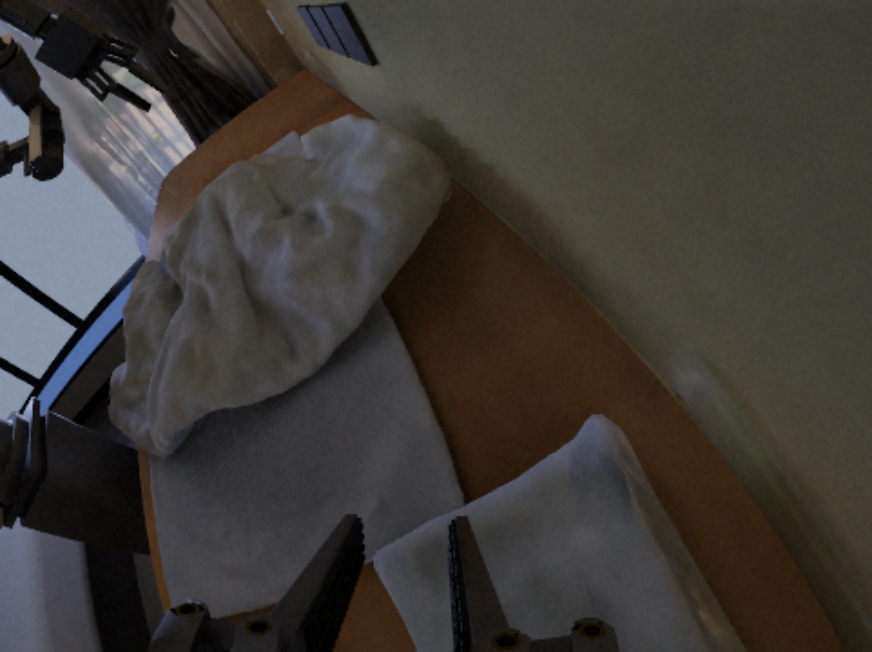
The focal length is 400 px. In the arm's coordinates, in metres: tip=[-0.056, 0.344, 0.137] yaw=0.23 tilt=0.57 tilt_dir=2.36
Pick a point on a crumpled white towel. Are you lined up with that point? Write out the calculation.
Crumpled white towel: at (363, 180)
Where the gripper would land: (445, 543)
Error right in the picture ~ -0.075 m
Error up in the picture ~ 0.307 m
Picture right, in the arm's axes = (cos(yaw), sin(yaw)) = (cos(0.23), sin(0.23)) = (0.974, 0.228)
Picture up, in the arm's axes = (-sin(yaw), cos(yaw)) = (-0.228, 0.974)
Move = error right * picture right + error up * picture up = -0.075 * (0.974, 0.228) + 0.307 * (-0.228, 0.974) = (-0.143, 0.282) m
Target = tip + move = (-0.056, 0.344) + (-0.143, 0.282) = (-0.199, 0.626) m
Length of the move = sqrt((-0.143)**2 + 0.282**2) = 0.316 m
Lined up (within 0.02 m)? 0.316 >= 0.02, so no
